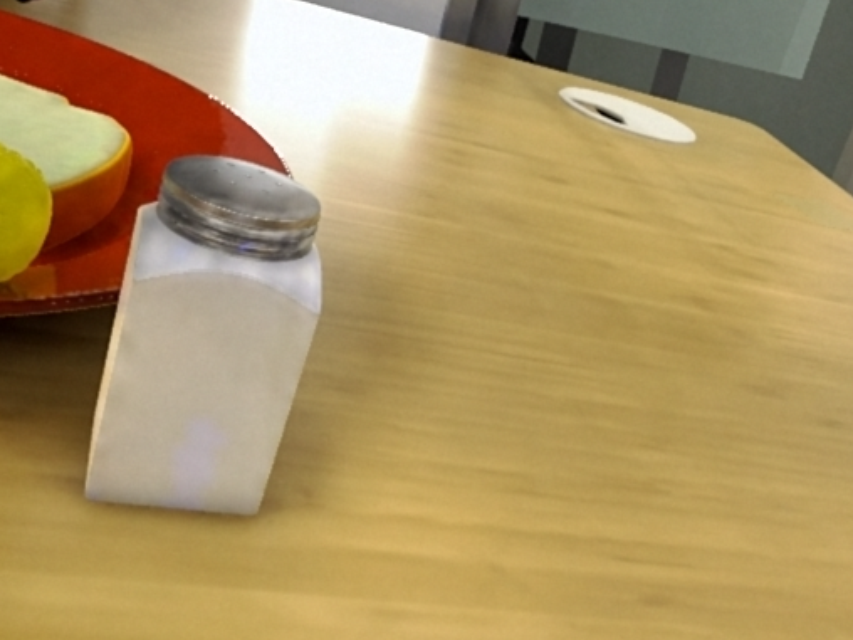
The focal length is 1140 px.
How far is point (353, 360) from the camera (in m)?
0.32
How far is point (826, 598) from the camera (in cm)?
28.4
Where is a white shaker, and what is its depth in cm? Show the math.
Position in the image: (227, 363)
Endpoints: (109, 348), (297, 387)
Size in pixels = sqrt((297 - 109)**2 + (387 - 348)**2) = 192 px
Real size ~ 3.6 cm
Distance from the camera = focal length * real size / size in pixels = 1140 * 3.6 / 192 = 21.4 cm
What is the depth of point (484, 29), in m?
0.83
